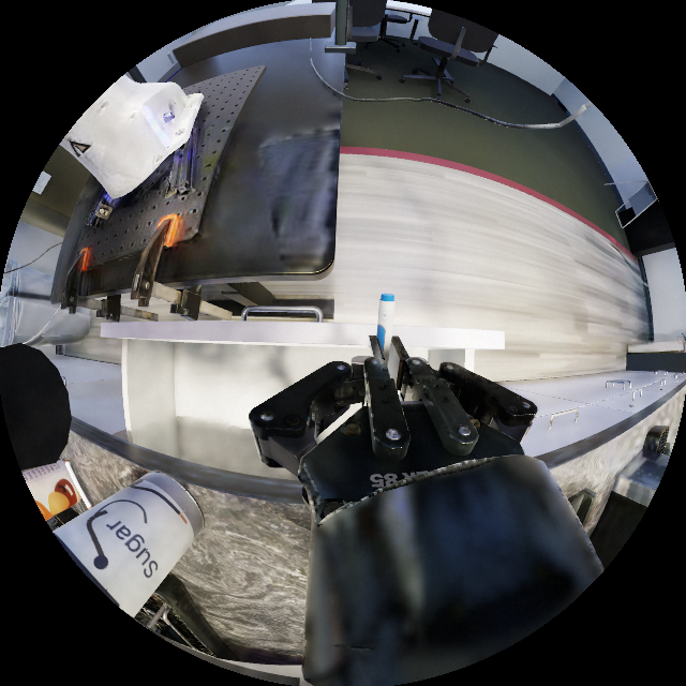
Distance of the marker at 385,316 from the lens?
~5.9 in
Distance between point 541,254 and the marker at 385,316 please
~62.3 in
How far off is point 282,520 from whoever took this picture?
~6.1 in
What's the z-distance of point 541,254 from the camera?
~40.9 in
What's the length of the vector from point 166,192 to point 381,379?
~13.2 in
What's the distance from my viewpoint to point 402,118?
~42.3 in
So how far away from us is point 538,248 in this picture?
~41.0 in
